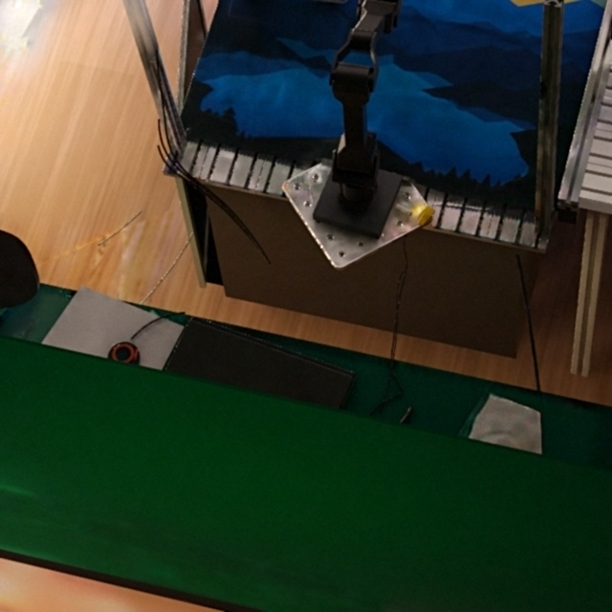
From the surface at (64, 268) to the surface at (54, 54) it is 0.60 meters.
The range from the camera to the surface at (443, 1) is 4.81 meters.
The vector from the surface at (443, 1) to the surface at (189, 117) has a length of 0.59 meters.
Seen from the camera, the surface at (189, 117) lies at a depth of 4.72 meters.
